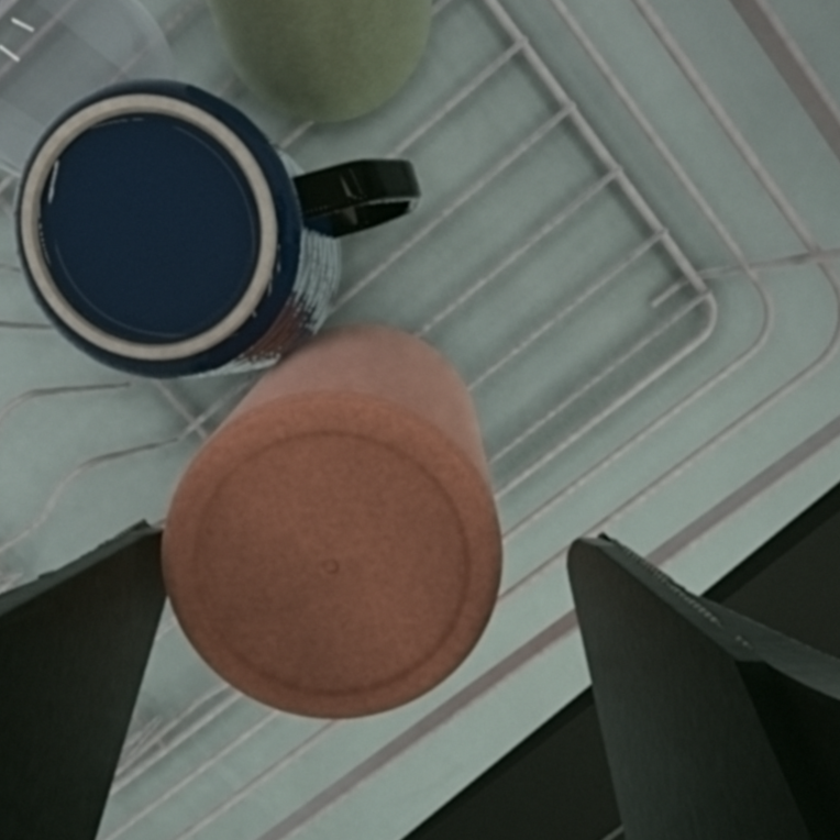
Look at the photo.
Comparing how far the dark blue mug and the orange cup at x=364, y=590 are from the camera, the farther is the dark blue mug.
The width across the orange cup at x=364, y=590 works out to 6 cm.
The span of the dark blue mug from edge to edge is 11 cm.
